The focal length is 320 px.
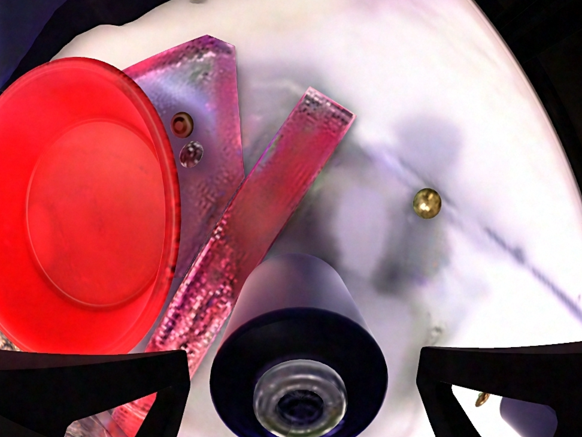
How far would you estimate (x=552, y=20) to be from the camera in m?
0.311

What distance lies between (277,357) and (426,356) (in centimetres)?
4.7

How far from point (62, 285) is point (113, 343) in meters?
0.082

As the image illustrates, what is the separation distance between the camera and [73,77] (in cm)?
12.0

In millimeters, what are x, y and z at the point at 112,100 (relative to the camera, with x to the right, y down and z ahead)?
(-93, -62, 138)

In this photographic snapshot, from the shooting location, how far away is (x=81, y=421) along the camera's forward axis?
152 mm

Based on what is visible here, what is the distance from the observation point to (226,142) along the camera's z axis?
0.164 meters

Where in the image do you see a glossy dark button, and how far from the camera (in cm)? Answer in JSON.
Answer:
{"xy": [196, 150], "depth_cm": 15.6}

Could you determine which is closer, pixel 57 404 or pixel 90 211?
pixel 57 404

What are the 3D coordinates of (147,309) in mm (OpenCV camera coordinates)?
(-59, 37, 116)

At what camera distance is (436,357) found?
0.260 feet

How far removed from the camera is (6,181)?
5.63 inches

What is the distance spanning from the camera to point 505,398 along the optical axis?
167mm

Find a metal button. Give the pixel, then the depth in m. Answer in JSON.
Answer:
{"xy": [422, 204], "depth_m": 0.162}

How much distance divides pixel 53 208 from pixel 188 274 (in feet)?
0.338

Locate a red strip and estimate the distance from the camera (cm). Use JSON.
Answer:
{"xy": [279, 184], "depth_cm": 16.3}

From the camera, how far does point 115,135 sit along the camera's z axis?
16.1 centimetres

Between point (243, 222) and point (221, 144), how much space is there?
44mm

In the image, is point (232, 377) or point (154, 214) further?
point (154, 214)

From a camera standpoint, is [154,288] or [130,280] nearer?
[154,288]

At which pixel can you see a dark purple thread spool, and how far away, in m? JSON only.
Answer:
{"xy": [317, 376], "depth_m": 0.073}
